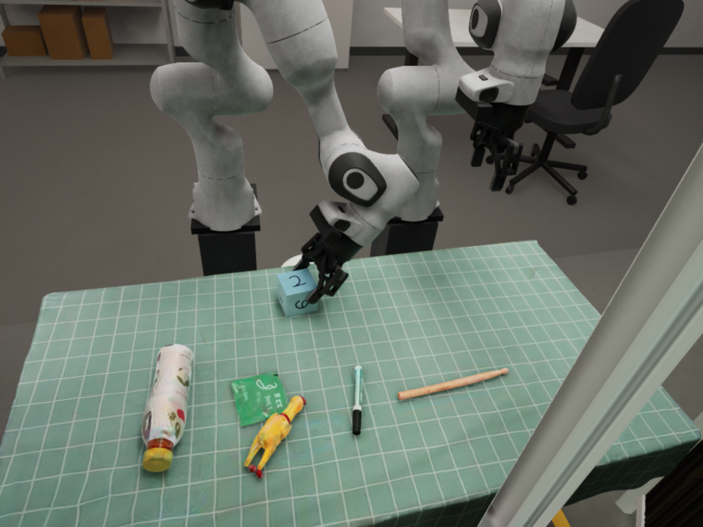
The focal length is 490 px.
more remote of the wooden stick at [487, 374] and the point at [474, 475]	the wooden stick at [487, 374]
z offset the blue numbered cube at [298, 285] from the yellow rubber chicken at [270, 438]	23 centimetres
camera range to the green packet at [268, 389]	90 centimetres
